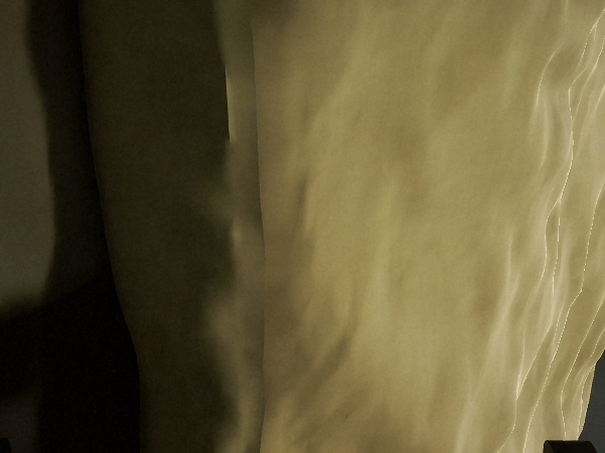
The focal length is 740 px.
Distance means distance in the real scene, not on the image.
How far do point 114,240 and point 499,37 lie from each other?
0.078 m

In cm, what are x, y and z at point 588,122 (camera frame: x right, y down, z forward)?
(8.3, -3.0, 21.5)

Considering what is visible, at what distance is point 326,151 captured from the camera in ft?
0.391

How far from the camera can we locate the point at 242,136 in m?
0.115

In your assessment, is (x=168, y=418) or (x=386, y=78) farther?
(x=168, y=418)

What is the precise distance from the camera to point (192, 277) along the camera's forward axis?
126 mm

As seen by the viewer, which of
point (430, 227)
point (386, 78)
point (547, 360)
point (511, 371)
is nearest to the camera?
point (386, 78)

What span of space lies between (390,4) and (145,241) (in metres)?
0.057

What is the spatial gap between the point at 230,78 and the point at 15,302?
2.19 inches

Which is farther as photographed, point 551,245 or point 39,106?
point 551,245

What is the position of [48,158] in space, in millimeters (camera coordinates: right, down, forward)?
(-43, -11, 125)

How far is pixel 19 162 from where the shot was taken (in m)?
0.121

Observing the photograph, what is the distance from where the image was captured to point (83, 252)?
0.445 feet

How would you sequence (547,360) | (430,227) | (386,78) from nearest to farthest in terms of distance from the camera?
(386,78)
(430,227)
(547,360)

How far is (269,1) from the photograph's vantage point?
108 mm

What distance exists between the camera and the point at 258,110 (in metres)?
0.113

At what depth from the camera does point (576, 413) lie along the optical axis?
0.345 meters

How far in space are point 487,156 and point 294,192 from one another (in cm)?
4.4

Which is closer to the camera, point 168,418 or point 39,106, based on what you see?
point 39,106

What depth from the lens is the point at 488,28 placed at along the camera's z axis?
0.128m

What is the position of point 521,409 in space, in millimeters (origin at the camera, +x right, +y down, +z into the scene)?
(66, 55, 221)

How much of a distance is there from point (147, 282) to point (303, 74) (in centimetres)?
4.6

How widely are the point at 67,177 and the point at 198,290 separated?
3.0 centimetres
